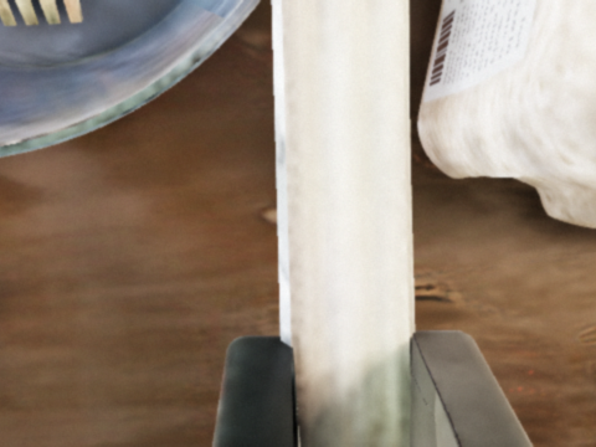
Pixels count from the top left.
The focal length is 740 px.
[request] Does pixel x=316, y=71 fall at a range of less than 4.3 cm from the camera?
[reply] No
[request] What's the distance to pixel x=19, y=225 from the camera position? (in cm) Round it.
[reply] 22 cm
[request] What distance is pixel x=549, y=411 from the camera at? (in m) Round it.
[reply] 0.23 m
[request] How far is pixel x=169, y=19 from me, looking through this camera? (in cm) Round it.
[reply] 20 cm
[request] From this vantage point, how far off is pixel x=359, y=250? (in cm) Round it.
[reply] 7 cm
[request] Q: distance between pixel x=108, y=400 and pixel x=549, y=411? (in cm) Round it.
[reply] 13 cm
